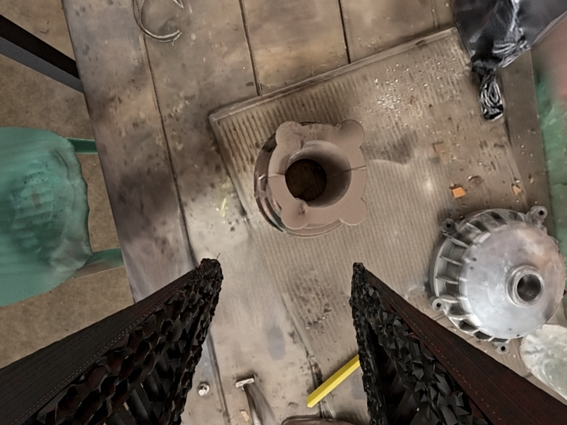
Can you see if the black plastic bag located at (496, 2) is left of the fingertips? Format: JSON
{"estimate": false}
Which of the yellow handled wire brush and the finned engine cylinder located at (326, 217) sits nearer to my fingertips? Format: JSON
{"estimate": "finned engine cylinder"}
How far in the gripper's pointing direction does the open metal ring lie beyond the fingertips, in centimeters? Round it. Format: JSON
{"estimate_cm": 26}
Are the jaws nearer the spot at pixel (447, 264) or the spot at pixel (475, 132)? Format: JSON
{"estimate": "spot at pixel (447, 264)"}
Should the TCP slide left or right to align with the grey metal finned cover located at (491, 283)? Format: JSON
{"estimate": "right"}
